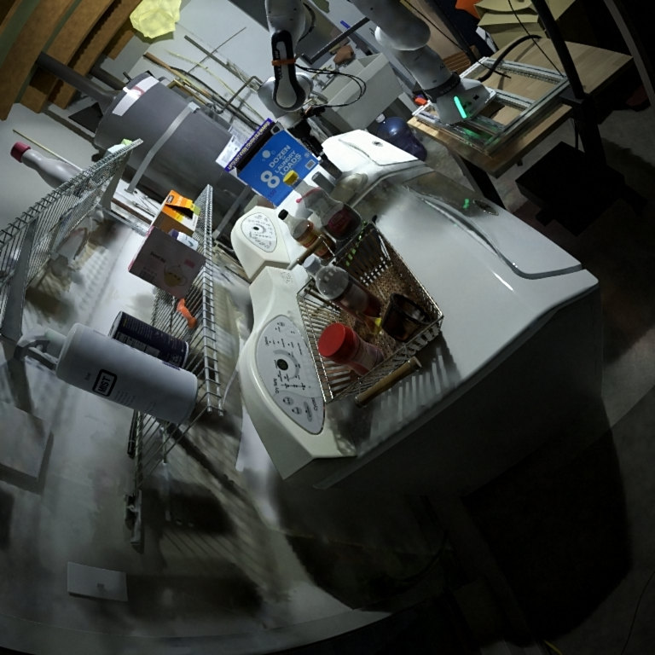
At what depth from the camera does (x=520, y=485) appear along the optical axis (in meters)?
1.06

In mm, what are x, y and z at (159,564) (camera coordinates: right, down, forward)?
(-307, 432, 448)

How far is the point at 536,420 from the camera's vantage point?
81.3 centimetres

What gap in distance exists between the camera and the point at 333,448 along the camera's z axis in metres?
0.58

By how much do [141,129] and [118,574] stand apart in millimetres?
1716

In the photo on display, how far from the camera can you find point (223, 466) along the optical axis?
0.76 m

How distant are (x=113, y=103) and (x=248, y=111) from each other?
1355 millimetres

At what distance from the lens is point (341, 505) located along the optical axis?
3.151 feet

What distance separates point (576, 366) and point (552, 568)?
2.719ft

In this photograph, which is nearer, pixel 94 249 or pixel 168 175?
pixel 94 249

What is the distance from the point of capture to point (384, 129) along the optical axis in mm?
2185

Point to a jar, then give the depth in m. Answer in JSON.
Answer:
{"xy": [372, 357], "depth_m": 0.615}

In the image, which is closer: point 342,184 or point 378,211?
point 378,211

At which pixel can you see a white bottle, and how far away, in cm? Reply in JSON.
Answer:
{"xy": [131, 370], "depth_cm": 38.3}

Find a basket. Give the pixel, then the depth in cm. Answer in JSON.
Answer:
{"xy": [370, 395], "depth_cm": 46.8}

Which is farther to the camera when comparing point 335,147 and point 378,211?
point 335,147

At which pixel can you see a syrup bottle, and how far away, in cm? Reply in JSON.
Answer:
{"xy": [324, 207], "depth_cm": 84.8}

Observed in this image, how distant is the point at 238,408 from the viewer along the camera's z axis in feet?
3.19

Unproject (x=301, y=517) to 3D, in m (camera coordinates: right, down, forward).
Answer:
(-0.071, 0.516, 0.806)

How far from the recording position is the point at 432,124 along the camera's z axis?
100.6cm

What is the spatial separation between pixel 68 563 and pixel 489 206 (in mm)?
1095
